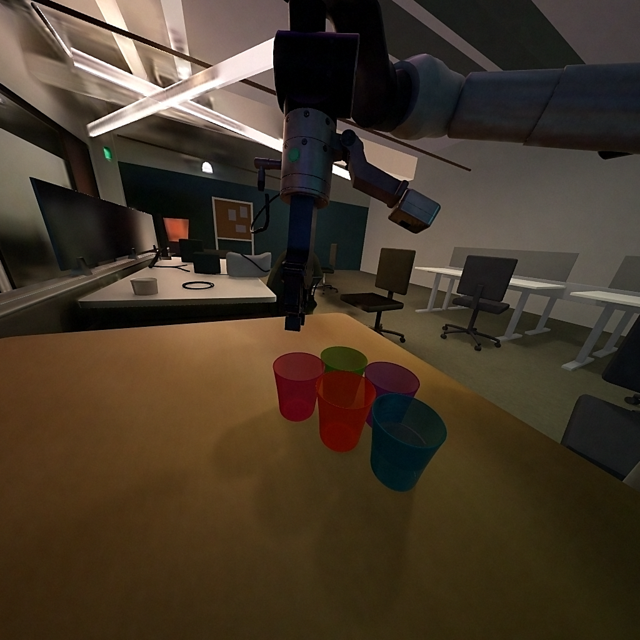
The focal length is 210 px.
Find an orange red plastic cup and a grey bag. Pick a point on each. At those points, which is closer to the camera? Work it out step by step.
Orange red plastic cup: at (339, 395), depth ≈ 30.4 cm
Grey bag: at (249, 269), depth ≈ 130.9 cm
Compare the depths: 30.4 < 130.9
Closer to the camera: orange red plastic cup
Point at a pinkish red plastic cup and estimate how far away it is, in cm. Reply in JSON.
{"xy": [298, 382], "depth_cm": 26.8}
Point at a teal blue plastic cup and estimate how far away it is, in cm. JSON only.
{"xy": [405, 450], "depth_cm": 19.5}
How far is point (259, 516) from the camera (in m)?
0.198
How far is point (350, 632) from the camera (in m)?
0.143
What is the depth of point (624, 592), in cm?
17.1
